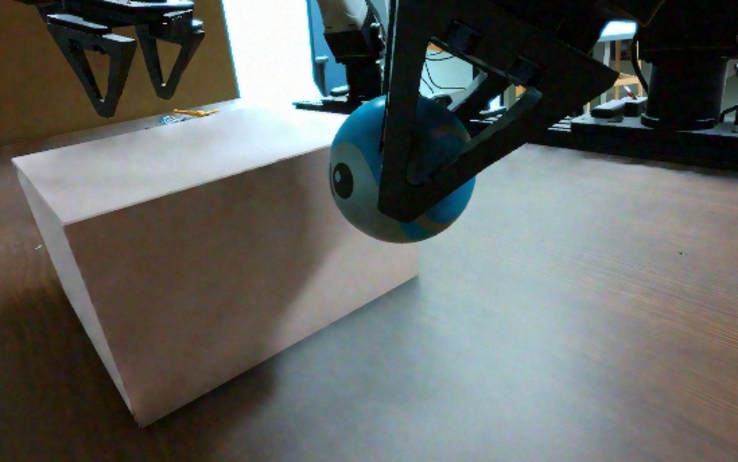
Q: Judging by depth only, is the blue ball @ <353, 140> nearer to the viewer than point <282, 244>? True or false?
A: True.
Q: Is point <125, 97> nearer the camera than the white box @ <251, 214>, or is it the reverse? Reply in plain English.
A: Between point <125, 97> and the white box @ <251, 214>, the one closer to the camera is the white box @ <251, 214>.
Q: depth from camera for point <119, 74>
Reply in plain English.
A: Point <119, 74> is at a depth of 401 mm.
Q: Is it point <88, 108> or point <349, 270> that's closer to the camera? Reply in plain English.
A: Of point <349, 270> and point <88, 108>, the one nearer the lens is point <349, 270>.
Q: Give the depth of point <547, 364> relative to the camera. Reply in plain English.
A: The image puts point <547, 364> at a depth of 235 mm.
